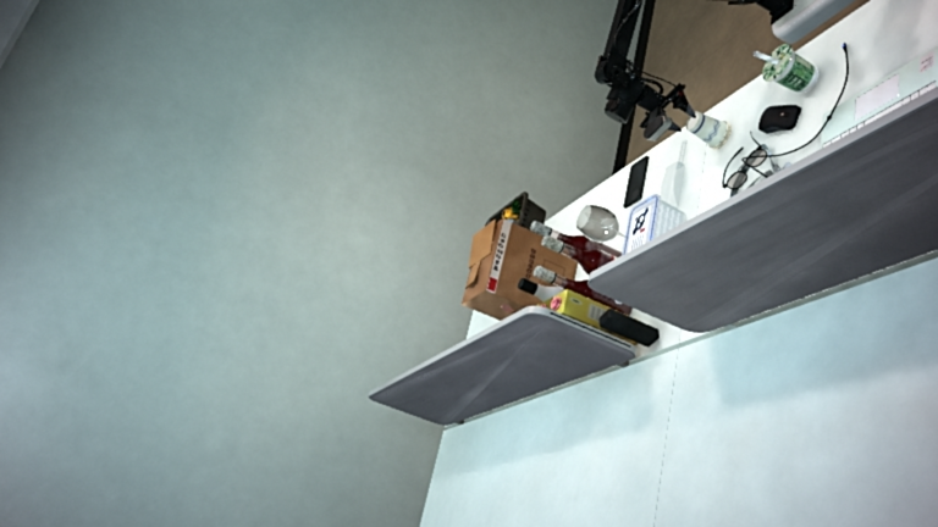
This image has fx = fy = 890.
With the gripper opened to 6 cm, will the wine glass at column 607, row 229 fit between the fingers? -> No.
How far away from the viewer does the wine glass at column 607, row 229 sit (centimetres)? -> 244 cm.
